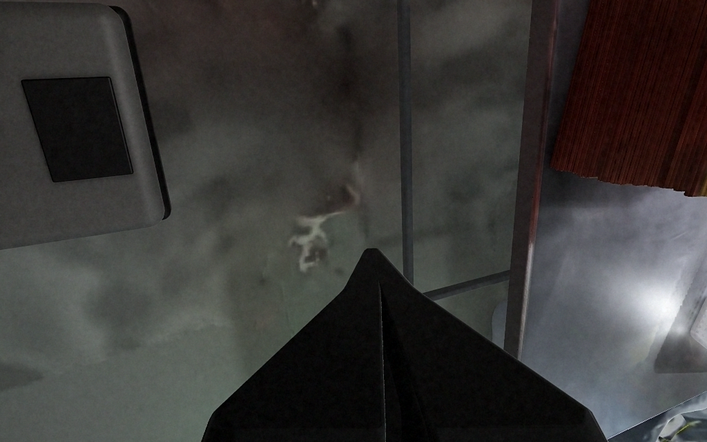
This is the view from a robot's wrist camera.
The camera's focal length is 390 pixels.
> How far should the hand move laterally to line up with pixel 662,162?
My estimate is 319mm to the right.
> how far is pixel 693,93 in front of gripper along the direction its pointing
Still 301mm.
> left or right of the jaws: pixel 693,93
right
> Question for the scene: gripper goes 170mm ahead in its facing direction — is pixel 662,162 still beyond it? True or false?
true
